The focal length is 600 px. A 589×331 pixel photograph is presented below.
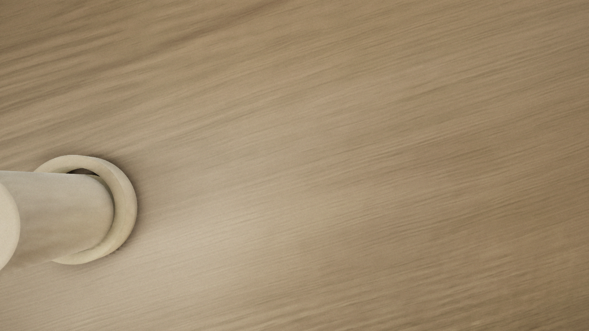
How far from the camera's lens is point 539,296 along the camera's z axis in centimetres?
24.2

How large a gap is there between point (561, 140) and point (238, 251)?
5.46 inches

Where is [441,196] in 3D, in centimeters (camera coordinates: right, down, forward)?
(6.0, 1.3, 24.4)

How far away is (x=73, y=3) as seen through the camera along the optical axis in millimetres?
247

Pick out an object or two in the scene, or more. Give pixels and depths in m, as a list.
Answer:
- wooden ring [124,215]: 0.227 m

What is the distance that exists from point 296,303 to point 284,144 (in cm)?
6.5

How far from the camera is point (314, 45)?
246 mm

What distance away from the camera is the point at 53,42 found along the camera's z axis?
246 millimetres

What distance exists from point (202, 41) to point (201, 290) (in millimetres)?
102

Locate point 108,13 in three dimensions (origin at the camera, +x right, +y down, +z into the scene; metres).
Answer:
(-0.076, -0.063, 0.247)

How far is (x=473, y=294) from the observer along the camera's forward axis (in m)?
0.242

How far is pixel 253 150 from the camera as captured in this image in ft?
0.802

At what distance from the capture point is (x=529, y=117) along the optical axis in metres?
0.244

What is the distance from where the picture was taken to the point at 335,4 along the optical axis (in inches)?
9.70

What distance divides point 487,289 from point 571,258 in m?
0.037
